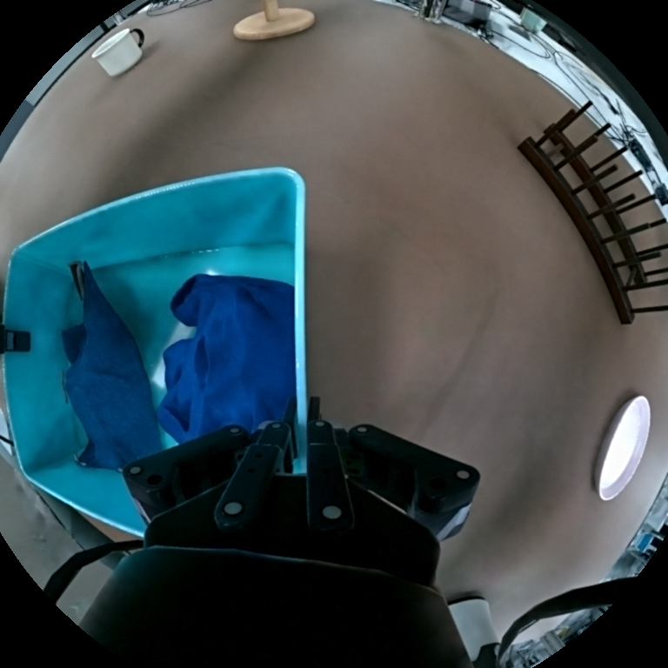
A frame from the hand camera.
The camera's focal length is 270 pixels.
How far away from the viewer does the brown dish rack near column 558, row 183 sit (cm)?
22.1

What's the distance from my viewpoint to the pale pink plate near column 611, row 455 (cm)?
23.2

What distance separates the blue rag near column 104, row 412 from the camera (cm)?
17.8

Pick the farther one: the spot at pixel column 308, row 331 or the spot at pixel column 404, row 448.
spot at pixel column 308, row 331

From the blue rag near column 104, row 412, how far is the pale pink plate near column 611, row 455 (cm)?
68.2

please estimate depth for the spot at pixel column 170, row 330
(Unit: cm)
22.0

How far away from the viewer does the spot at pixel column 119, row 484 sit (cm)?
16.6

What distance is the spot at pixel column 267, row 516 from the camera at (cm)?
6.2

